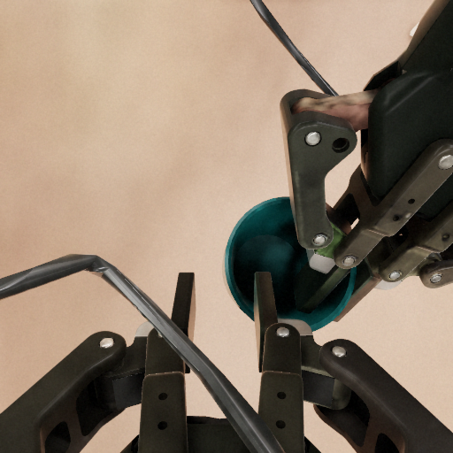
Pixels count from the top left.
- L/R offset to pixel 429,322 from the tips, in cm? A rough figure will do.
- 25 cm right
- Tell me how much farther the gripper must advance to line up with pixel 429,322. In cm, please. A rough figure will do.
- 24 cm
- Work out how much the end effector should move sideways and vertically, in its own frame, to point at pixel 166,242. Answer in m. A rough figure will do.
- 0.07 m left / 0.12 m down
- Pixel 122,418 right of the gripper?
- No
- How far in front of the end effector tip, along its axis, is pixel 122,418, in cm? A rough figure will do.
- 14 cm
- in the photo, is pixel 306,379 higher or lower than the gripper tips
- Lower
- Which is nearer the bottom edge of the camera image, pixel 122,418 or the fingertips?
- Pixel 122,418
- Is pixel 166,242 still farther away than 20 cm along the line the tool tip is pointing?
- Yes
